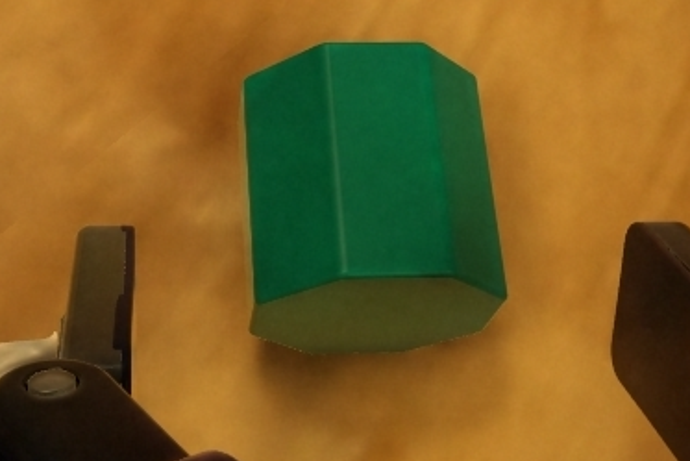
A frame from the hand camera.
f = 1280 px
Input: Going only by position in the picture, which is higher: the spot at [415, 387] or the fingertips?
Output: the fingertips
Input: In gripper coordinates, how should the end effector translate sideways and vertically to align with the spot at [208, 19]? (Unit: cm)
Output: 1.8cm to the left; 1.5cm up
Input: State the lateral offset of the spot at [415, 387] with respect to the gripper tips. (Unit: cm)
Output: 1.4cm to the right
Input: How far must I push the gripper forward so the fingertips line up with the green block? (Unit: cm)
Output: approx. 1.7cm
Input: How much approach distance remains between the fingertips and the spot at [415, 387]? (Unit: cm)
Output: approx. 2.7cm
